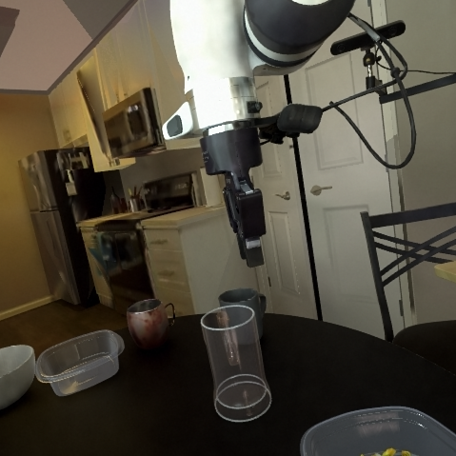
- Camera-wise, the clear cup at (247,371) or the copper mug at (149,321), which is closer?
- That would be the clear cup.
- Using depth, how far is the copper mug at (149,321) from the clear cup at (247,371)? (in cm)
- The distance is about 32.8 centimetres.
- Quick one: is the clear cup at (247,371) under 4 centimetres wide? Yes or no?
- No
